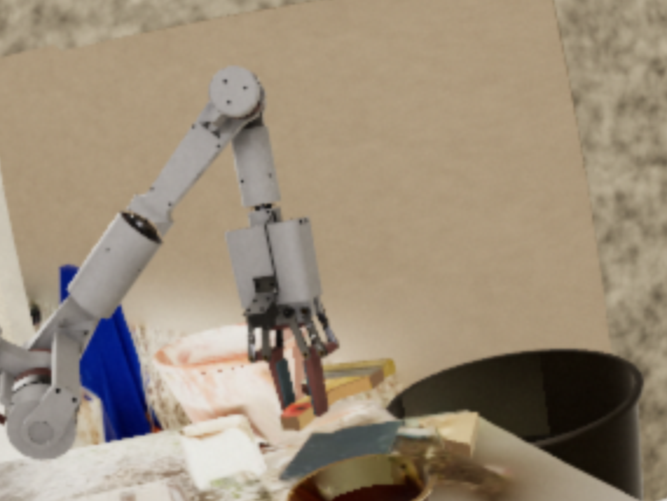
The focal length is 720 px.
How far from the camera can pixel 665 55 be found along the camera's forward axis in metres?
1.67

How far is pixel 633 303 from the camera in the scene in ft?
5.71

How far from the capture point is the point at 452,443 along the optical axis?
0.93m

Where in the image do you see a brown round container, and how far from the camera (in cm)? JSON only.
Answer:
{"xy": [394, 485], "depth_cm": 85.0}

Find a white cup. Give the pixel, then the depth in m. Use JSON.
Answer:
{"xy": [239, 457], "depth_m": 0.969}

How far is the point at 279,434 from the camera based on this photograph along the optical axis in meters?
1.09

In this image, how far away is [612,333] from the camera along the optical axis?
1.74m

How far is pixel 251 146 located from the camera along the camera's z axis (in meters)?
0.70

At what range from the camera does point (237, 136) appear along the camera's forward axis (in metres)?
0.71

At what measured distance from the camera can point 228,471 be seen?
0.97m
